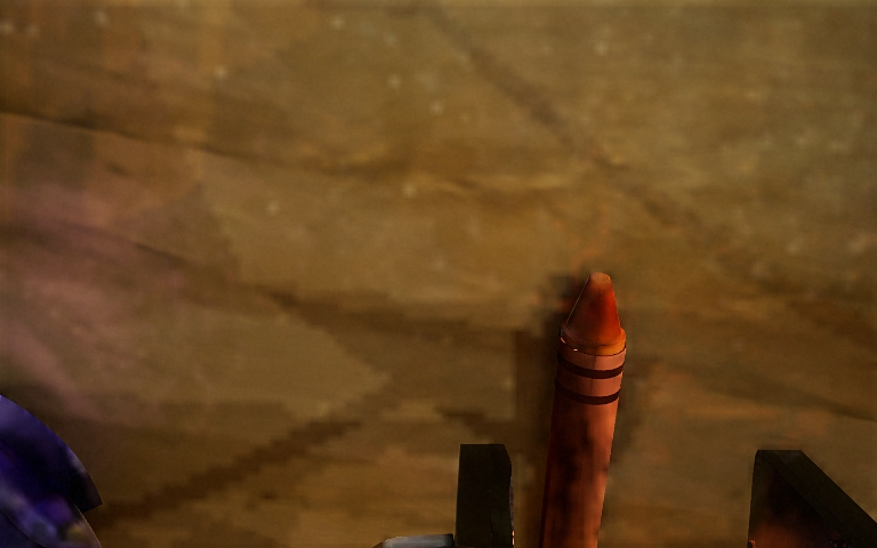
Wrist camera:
[INFO] pixel <279, 380> lateral offset from the fingertips: 0.058 m to the left
[INFO] jaws-to-pixel <126, 199> translation: 0.078 m to the left, 0.048 m up, 0.006 m forward
[INFO] pixel <279, 380> forward distance from tips along the gripper's pointing direction: 0.020 m
[INFO] pixel <177, 539> side relative to gripper (left/right): Left
[INFO] Image up/down needed from the gripper axis for pixel <177, 539>: Down
